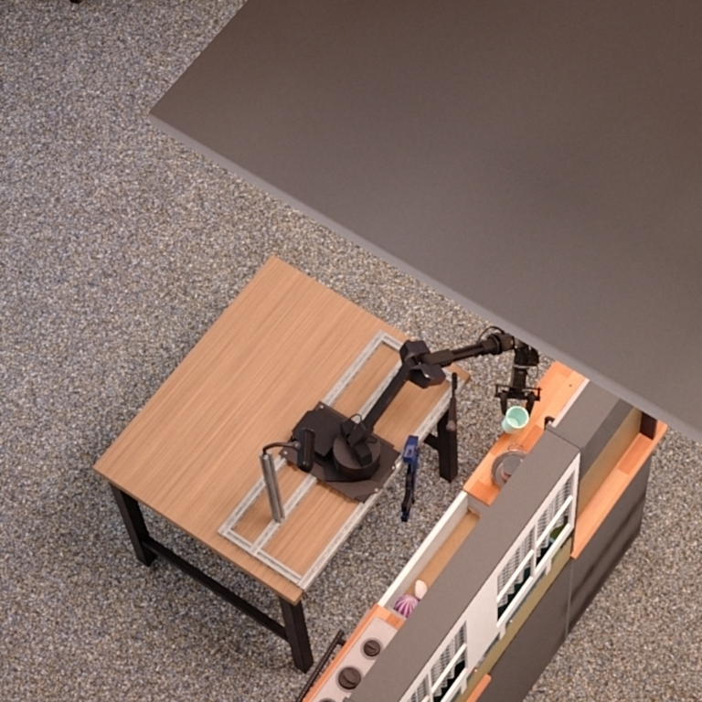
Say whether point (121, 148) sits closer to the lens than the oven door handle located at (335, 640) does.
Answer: No
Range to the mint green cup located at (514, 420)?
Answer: 4.52 m
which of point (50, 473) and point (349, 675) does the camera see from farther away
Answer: Point (50, 473)
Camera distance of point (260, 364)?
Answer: 4.71 m
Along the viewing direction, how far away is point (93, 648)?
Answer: 4.98 m
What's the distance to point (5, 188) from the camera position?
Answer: 5.61 m
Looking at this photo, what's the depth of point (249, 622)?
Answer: 4.99 m
